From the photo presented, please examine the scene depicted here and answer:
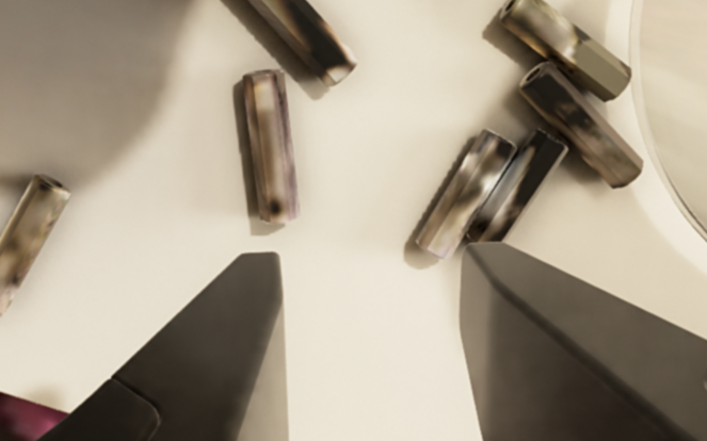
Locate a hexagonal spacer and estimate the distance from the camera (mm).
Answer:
[272, 85], 160 mm

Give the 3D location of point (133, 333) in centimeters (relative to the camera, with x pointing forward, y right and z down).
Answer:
(17.4, -3.6, 1.9)

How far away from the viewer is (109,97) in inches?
6.47

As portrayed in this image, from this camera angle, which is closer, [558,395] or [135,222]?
[558,395]

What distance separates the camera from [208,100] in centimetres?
16.6

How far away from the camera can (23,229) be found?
16.2 cm

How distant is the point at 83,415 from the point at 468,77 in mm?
111

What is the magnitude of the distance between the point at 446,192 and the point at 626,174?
0.03 meters

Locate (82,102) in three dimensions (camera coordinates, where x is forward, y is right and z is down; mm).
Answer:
(164, -42, -18)

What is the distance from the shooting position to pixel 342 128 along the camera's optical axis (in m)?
0.17

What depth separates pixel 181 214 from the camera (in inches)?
6.69

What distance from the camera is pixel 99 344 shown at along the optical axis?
0.571 ft

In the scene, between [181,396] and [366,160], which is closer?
[181,396]

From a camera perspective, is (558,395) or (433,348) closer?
(558,395)

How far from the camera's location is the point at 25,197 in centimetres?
16.3

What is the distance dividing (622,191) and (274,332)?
0.10 meters

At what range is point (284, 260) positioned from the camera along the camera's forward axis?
173 millimetres
